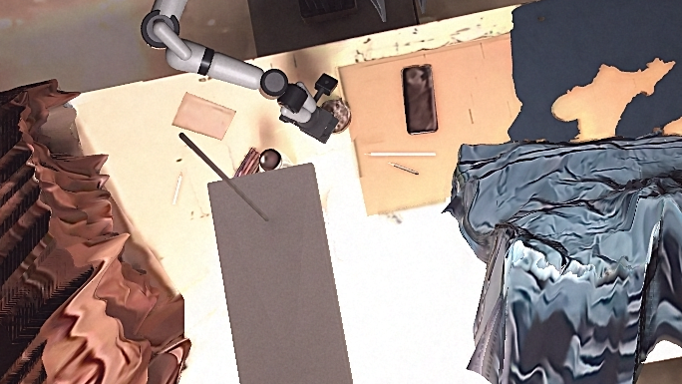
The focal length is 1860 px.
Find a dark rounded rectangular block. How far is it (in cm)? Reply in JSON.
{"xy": [414, 95], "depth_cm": 457.4}
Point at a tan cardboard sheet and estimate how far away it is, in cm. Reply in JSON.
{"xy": [377, 119], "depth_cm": 458.8}
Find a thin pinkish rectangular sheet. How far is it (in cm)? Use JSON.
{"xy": [189, 110], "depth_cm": 465.7}
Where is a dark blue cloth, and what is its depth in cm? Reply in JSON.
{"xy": [655, 29], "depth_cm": 451.9}
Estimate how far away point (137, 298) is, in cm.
435.2
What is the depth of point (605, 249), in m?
4.256
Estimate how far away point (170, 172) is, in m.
4.630
